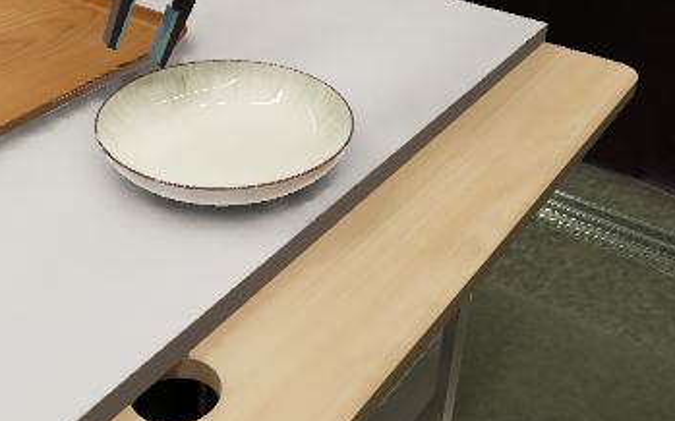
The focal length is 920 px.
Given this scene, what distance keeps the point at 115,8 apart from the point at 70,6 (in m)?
0.276

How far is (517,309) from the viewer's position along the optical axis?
60.46 inches

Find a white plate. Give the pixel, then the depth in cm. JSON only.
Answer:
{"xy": [198, 114], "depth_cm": 69.6}

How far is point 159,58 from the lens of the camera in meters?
0.622

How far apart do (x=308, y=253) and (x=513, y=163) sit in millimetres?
197

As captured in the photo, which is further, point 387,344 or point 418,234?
point 418,234

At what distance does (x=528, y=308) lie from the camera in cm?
154.1

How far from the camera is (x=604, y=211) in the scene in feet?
5.554

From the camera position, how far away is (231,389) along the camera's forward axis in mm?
508

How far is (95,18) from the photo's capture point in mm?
842

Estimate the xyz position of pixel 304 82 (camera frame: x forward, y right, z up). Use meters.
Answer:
(0.705, -0.025, 0.099)

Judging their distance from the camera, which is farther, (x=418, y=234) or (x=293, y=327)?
(x=418, y=234)

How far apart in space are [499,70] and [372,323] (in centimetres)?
34.4

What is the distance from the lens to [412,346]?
54.3 cm

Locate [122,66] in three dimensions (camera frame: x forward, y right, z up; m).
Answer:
(0.738, -0.174, 0.117)

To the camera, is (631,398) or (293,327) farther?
(631,398)

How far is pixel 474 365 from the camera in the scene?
142.6 cm

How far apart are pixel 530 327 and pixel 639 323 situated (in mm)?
179
